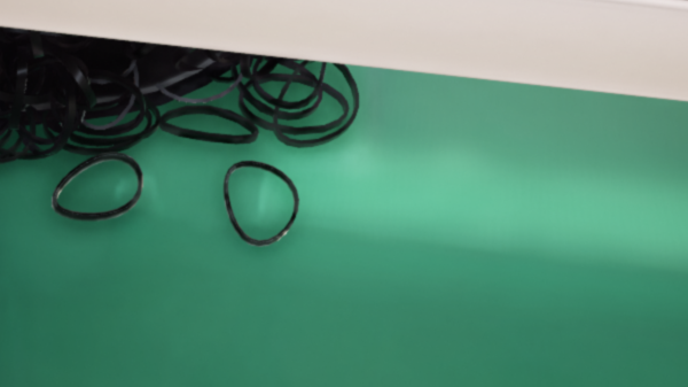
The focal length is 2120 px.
| distance from camera to the loose rubber ring at column 108, row 216 | 692 mm |
| the spot at column 63, row 1 or the spot at column 147, row 46 in front | The spot at column 63, row 1 |
| the spot at column 251, row 20 depth value | 283 mm |
